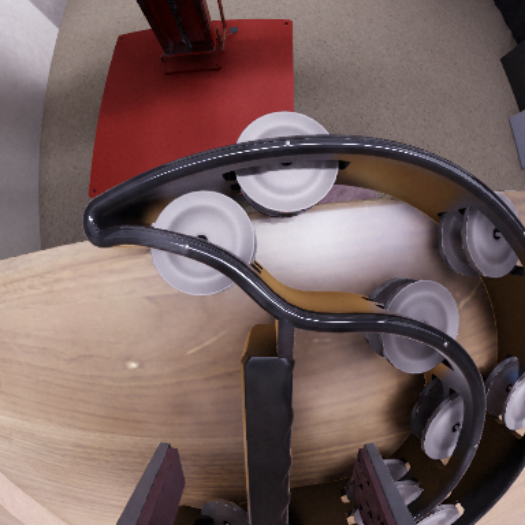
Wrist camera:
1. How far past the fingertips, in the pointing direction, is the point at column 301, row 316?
approx. 0.005 meters
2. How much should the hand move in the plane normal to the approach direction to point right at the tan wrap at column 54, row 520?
left 0.186 meters, then down 0.159 meters
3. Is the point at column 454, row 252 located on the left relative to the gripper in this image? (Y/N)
N
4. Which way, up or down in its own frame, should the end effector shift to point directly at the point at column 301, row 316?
up
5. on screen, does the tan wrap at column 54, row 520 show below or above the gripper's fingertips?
below
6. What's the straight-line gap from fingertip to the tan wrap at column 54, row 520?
approx. 0.247 meters
